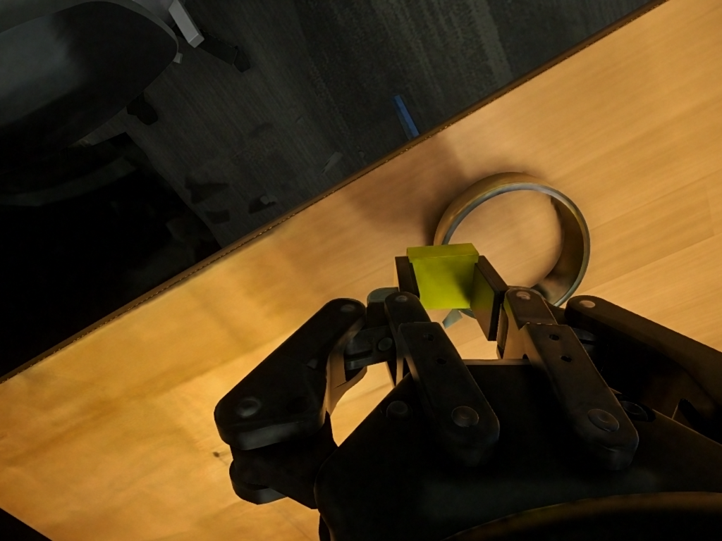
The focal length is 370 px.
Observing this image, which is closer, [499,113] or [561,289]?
[499,113]

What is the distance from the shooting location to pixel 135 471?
0.323 m

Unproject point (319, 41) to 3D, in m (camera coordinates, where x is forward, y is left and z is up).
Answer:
(0.930, 0.104, 0.579)

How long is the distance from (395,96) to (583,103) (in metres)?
0.876

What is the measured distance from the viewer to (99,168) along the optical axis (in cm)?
102.3

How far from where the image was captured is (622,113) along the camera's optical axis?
0.197 meters

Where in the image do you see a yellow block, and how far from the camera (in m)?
[431, 268], 0.158 m

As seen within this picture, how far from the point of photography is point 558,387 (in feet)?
0.261

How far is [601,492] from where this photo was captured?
65 millimetres

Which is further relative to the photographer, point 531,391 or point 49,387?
point 49,387

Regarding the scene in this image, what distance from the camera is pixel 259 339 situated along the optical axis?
26.1 cm

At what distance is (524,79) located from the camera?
0.197 m

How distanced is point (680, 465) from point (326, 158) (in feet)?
3.479

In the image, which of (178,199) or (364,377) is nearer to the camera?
(364,377)

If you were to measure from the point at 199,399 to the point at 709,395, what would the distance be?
29.7 centimetres

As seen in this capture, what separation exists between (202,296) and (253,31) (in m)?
0.927

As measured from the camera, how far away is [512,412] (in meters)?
0.082

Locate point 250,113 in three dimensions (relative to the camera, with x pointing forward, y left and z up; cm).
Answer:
(100.2, 30.0, 42.8)

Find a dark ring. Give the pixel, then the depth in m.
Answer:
(567, 269), 0.221 m
